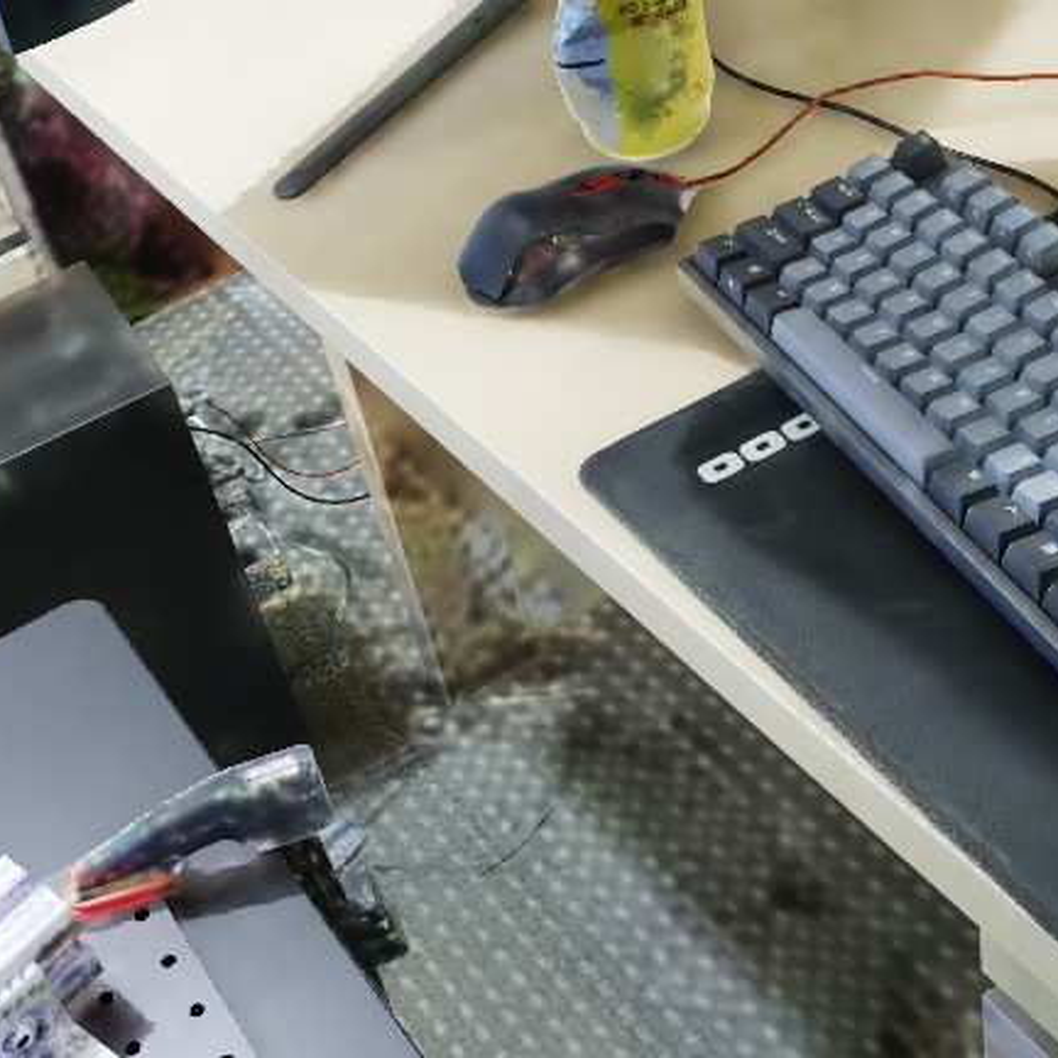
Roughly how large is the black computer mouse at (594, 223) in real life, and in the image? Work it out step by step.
Actual span ≈ 12.2 cm
Edges: (458, 269), (697, 189)
Span in the image = √((697 - 458)² + (269 - 189)²) = 252 px
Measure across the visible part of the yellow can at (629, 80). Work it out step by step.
Actual span ≈ 7.6 cm
Edges: (559, 80), (712, 80)
Span in the image = 712 - 559 = 153 px
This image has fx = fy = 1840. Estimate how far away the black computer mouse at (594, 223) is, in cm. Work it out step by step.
Distance = focal length · actual span / span in the image = 1840 · 12.2 / 252 = 89.1 cm
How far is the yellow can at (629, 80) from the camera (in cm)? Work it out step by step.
Distance = focal length · actual span / span in the image = 1840 · 7.6 / 153 = 91.4 cm
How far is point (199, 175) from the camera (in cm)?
104.8
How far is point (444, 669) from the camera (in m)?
1.735
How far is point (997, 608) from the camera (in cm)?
65.3
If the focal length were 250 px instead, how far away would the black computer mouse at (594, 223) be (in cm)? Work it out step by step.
Distance = focal length · actual span / span in the image = 250 · 12.2 / 252 = 12.1 cm
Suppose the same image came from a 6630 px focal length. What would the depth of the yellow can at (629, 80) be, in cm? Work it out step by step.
Distance = focal length · actual span / span in the image = 6630 · 7.6 / 153 = 329.3 cm
